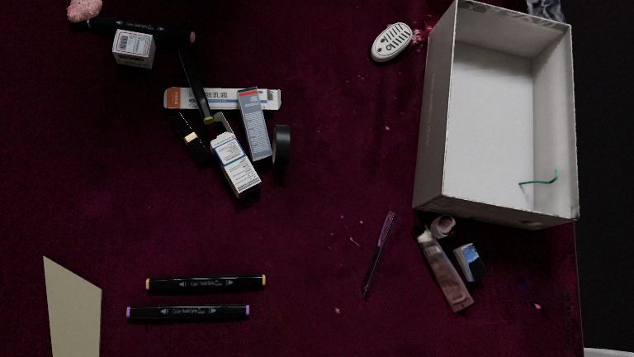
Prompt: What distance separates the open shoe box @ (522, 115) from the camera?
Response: Around 0.762 m

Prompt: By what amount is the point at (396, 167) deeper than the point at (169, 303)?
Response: Around 0.103 m

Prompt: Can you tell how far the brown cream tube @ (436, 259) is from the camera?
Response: Around 0.658 m

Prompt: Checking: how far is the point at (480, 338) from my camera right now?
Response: Around 0.661 m

